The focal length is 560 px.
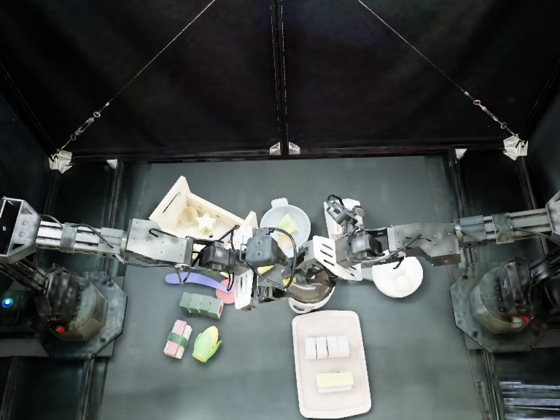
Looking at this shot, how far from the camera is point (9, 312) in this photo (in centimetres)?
122.2

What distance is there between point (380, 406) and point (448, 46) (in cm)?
75.8

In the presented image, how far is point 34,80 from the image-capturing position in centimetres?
122.6

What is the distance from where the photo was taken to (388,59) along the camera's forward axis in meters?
1.178

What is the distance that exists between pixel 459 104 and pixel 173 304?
0.814 meters

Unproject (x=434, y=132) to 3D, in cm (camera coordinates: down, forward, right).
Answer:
(-19.6, 140.7, 38.9)

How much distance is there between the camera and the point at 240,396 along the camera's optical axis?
3.894 feet

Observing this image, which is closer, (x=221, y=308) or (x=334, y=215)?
(x=334, y=215)

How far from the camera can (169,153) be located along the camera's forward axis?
1469 millimetres

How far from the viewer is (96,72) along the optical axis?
1.206 m

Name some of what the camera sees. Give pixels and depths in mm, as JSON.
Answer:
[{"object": "pot", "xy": [306, 309], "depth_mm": 1222}, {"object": "toy corn", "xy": [200, 349], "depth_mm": 1196}, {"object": "yellow block", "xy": [324, 380], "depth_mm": 1160}]

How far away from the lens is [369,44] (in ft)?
3.737

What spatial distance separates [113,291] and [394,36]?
2.720ft

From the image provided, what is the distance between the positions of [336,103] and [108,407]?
2.760ft

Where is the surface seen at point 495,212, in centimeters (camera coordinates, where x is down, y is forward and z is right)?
(0.6, 137.0, 52.9)

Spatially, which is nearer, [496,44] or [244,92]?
[496,44]

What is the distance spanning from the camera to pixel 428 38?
1.126 meters

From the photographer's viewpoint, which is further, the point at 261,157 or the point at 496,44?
the point at 261,157
